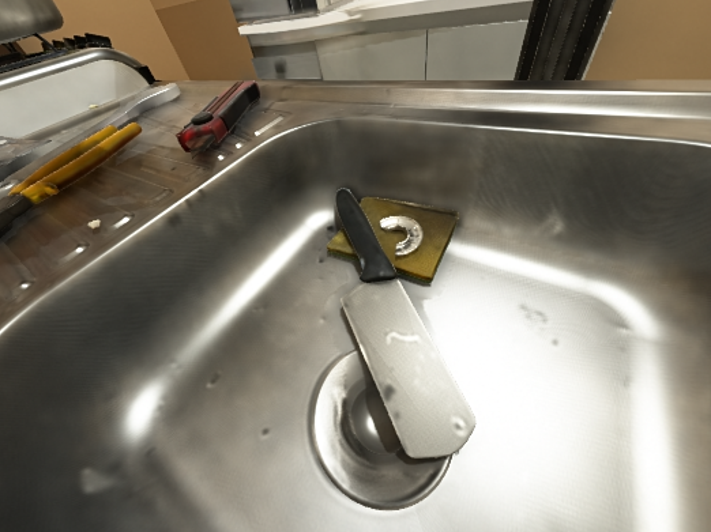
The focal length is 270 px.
**Find the distance between the black handled steel cleaver at pixel (446,422) and the camera. [cm] Roughly is fine. Return JSON.**
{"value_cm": 18}

**How far do you reckon the black handled steel cleaver at pixel (446,422) is from the yellow handled pliers at pixel (2,217) (cm)? Roughly is fine. Return JSON.**
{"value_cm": 37}

**What's the camera depth reading for the yellow handled pliers at pixel (2,217) (cm)? Roughly is fine. Return JSON.**
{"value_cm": 21}

